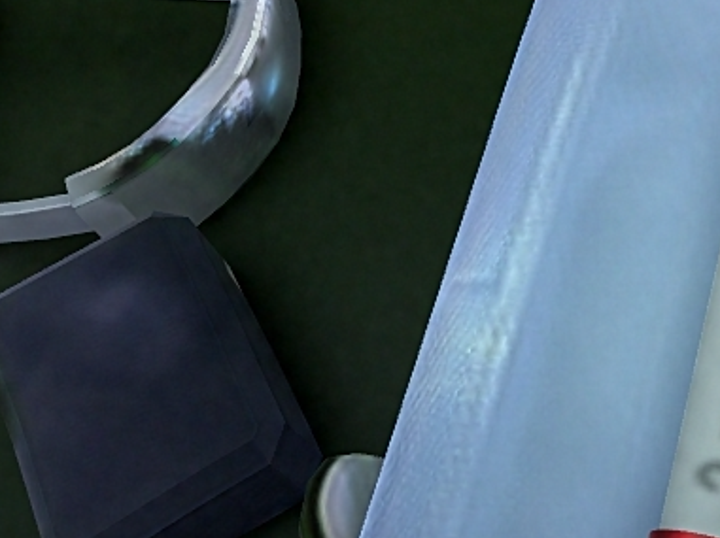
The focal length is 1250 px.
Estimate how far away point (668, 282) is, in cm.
26.1
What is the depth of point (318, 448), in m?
0.608
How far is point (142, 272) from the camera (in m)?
0.591
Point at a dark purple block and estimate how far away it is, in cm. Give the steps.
Location: (131, 459)
Endpoints: (20, 467), (266, 339)
Size in the image = √((266 − 20)² + (467 − 339)²) = 277 px
Physical size ≈ 12.5 cm
Depth = focal length × physical size / size in the image = 1250 × 12.5 / 277 = 56.4 cm
